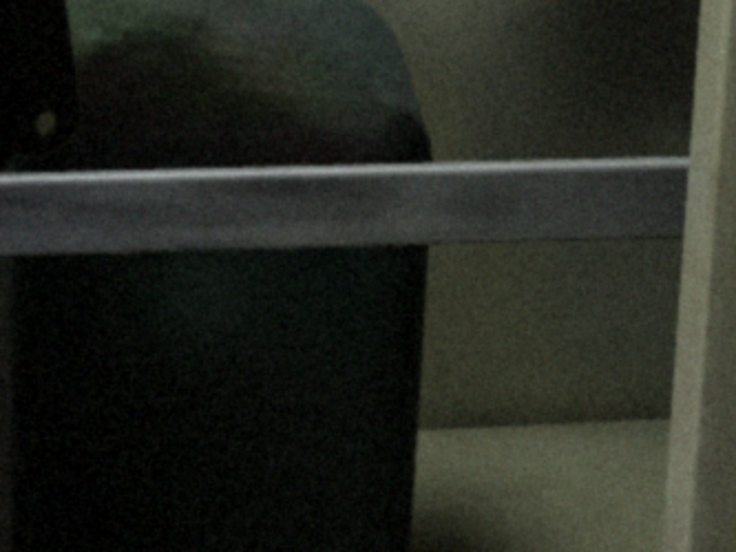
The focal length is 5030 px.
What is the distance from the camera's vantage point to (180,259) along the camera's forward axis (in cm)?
89.8

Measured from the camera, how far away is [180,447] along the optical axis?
3.013 ft

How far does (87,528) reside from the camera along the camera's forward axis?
925 millimetres

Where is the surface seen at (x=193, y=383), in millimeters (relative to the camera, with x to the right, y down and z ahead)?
(-32, 19, 912)

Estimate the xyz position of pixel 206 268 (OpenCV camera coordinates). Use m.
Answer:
(-0.029, -0.001, 0.900)

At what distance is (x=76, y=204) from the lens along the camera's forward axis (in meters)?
0.672

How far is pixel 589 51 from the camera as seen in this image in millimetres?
1023

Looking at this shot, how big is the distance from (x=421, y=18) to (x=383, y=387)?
0.120 m

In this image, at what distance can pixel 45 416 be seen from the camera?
915 millimetres

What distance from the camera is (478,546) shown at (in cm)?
102.7

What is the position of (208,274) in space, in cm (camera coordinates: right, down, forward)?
(-2.8, 0.0, 90.0)

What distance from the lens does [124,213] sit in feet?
2.211

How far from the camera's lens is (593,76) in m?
1.026

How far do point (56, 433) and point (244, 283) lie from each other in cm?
4.6
